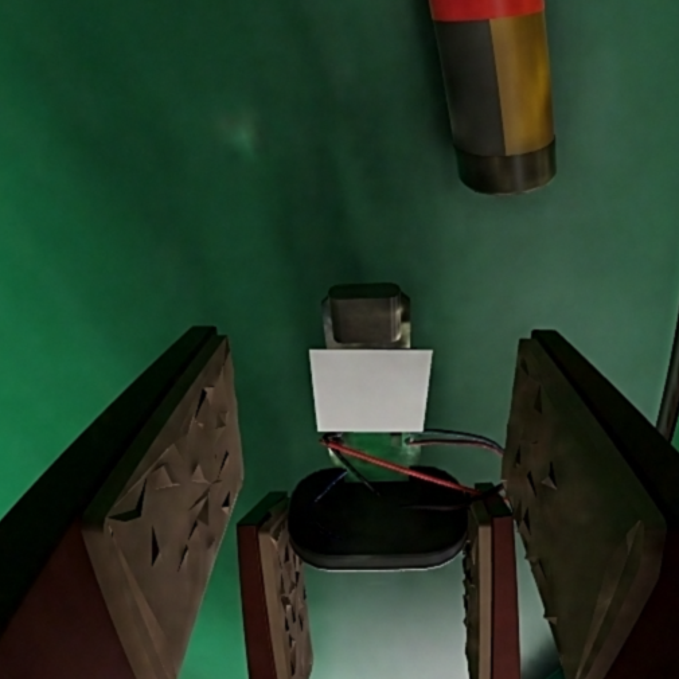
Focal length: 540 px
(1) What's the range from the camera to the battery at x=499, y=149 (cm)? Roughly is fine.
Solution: around 7 cm
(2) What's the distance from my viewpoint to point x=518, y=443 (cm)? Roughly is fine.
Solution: around 7 cm
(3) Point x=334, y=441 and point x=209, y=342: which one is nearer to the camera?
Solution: point x=209, y=342
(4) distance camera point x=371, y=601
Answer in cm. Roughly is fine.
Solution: around 21 cm
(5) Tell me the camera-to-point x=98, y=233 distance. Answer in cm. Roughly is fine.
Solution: around 10 cm
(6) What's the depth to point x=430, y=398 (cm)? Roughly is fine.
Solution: around 13 cm
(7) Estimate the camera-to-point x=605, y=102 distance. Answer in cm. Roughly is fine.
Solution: around 8 cm
